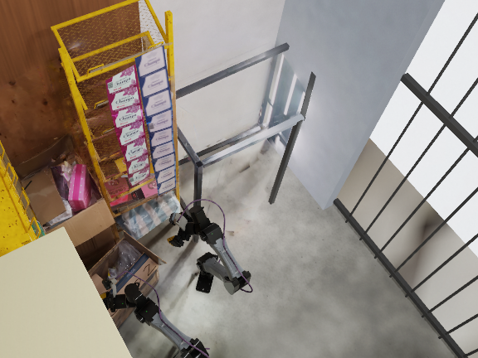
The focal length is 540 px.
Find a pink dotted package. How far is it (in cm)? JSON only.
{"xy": [82, 201], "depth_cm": 210.3}
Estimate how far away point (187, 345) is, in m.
2.005
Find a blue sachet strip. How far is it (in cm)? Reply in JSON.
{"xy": [148, 74], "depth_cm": 169.6}
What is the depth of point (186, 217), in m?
2.375
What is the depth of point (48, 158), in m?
2.219
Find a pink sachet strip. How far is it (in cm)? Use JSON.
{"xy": [131, 128], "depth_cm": 184.0}
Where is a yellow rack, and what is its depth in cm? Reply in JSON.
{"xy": [66, 63], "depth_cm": 153.6}
